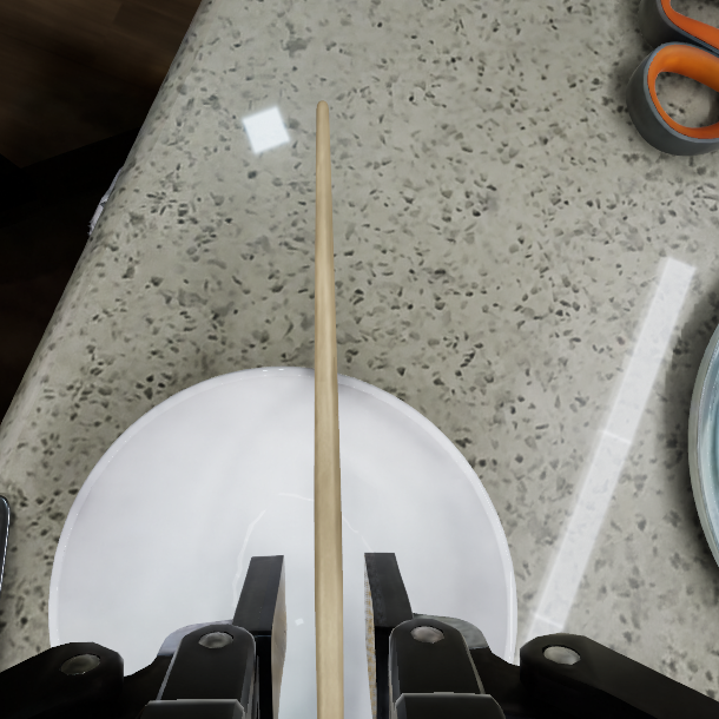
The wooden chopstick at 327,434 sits 0.162 metres from the camera.
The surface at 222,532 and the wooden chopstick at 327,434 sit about 0.076 metres from each other.
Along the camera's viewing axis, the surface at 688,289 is 0.237 metres out.
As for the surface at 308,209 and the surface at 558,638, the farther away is the surface at 308,209.
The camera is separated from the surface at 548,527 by 0.228 metres.
